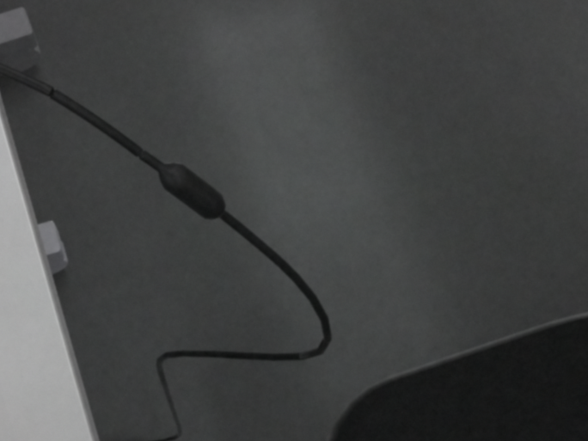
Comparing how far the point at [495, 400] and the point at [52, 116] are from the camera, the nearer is the point at [495, 400].
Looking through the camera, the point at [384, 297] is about 118.0 centimeters away.
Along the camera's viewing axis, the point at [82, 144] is 121.0 centimeters out.
